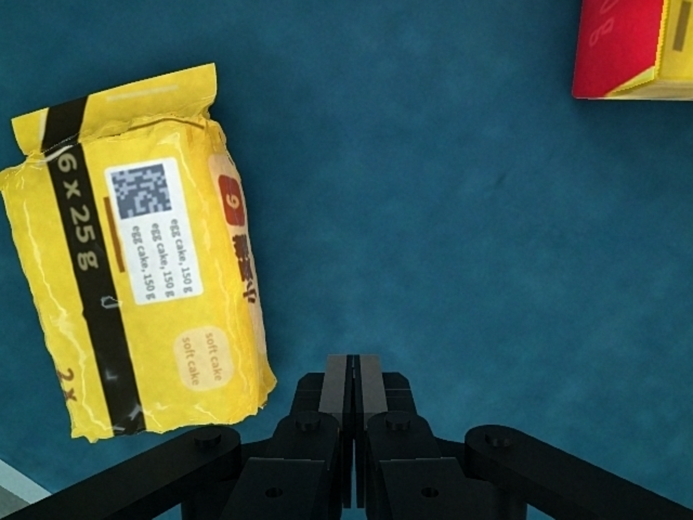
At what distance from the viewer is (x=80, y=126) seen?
24.8 cm

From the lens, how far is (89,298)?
9.17 inches

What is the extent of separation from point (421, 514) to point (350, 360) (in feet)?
0.237

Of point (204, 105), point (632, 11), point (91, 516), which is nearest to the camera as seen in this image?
point (91, 516)

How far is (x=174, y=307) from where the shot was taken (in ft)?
0.767

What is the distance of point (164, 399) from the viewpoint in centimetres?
24.1

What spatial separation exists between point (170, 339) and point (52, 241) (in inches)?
2.34

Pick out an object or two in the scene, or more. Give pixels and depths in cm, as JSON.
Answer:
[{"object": "yellow packet", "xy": [146, 308], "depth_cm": 23.4}]

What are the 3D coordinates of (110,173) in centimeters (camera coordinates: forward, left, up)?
(22.4, 9.0, 3.3)

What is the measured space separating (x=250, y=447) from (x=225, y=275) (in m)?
0.128

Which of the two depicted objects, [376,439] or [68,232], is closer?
[376,439]

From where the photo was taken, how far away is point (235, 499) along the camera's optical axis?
0.082 metres

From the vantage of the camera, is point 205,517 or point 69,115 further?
point 69,115

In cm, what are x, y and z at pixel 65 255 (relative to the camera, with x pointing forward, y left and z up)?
(23.0, 11.0, 0.2)

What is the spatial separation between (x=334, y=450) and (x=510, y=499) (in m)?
0.032

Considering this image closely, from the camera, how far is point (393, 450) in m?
0.104

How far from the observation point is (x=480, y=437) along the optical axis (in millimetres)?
108

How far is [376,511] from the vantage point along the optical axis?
0.112 metres
